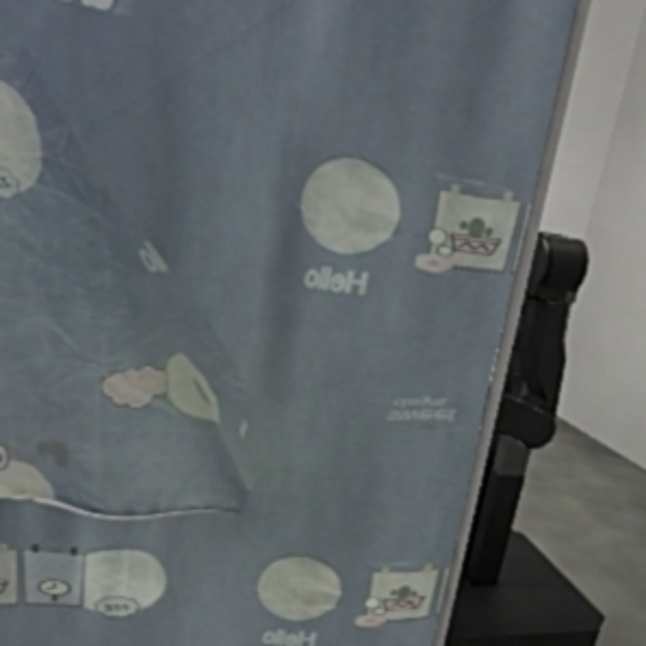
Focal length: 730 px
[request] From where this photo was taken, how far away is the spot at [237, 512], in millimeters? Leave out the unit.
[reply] 1230
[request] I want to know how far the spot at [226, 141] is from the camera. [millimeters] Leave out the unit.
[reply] 1096
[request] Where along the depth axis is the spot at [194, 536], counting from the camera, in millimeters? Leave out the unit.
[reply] 1228
